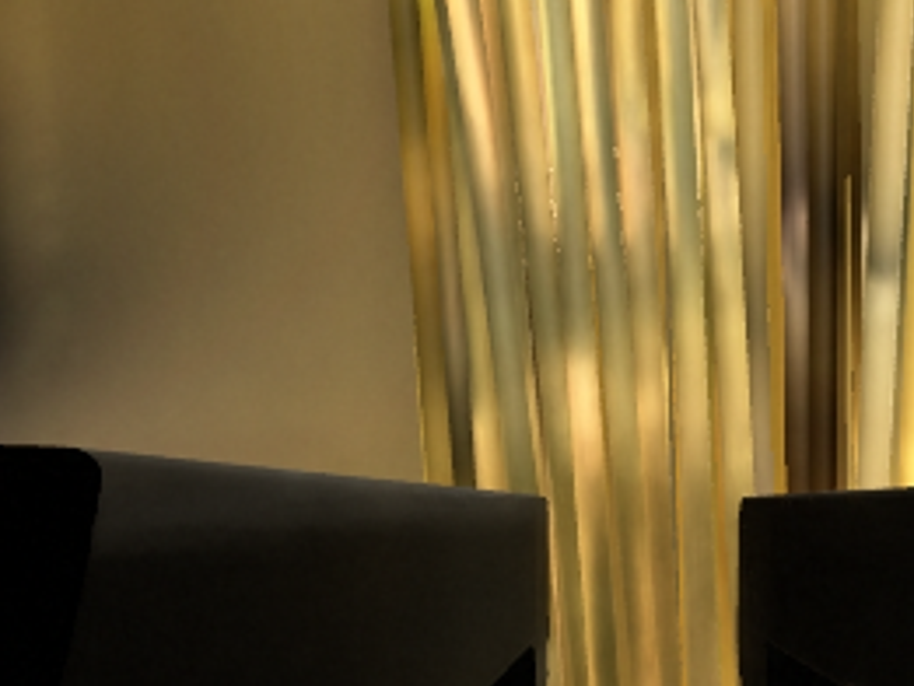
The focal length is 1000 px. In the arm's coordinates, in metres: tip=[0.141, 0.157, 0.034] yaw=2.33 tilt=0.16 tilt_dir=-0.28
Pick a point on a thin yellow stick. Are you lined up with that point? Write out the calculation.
Thin yellow stick: pixel (600, 120)
Going straight down, the gripper lands at: (679, 382)
Error right in the picture ≈ -0.007 m
Error up in the picture ≈ 0.036 m
Picture right, in the arm's axes = (cos(yaw), sin(yaw)) = (cos(2.33), sin(2.33)) = (-0.688, 0.725)
Picture up, in the arm's axes = (-sin(yaw), cos(yaw)) = (-0.725, -0.688)
Move = error right * picture right + error up * picture up = -0.007 * (-0.688, 0.725) + 0.036 * (-0.725, -0.688) = (-0.021, -0.030) m
Goal = tip + move = (0.141, 0.157) + (-0.021, -0.030) = (0.120, 0.127) m
Length of the move = sqrt((-0.021)^2 + (-0.030)^2) = 0.037 m
Lined up (within 0.02 m)? 0.037 >= 0.02, so no
